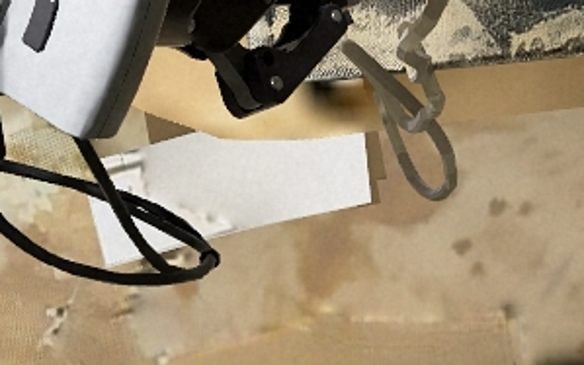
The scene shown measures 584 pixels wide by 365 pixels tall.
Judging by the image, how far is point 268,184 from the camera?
207.1 centimetres

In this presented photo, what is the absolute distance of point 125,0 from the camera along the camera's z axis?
0.589 meters

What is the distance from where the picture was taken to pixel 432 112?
1119mm

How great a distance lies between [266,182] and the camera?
2072 mm

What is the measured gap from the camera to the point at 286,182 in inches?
81.50

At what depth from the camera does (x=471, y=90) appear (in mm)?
1776

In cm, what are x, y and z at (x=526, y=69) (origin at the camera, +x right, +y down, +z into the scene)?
(22.9, -11.0, 177.4)

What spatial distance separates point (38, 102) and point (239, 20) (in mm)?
115

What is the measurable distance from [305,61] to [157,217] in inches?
6.43

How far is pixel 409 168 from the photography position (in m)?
1.443

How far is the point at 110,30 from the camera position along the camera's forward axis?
594 mm

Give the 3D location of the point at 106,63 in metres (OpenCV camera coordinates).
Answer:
(-0.061, -0.039, 0.598)

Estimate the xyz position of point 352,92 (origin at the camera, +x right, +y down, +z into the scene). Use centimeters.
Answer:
(5.9, -8.8, 178.5)

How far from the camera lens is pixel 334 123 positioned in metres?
1.783

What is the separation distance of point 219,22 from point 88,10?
109mm
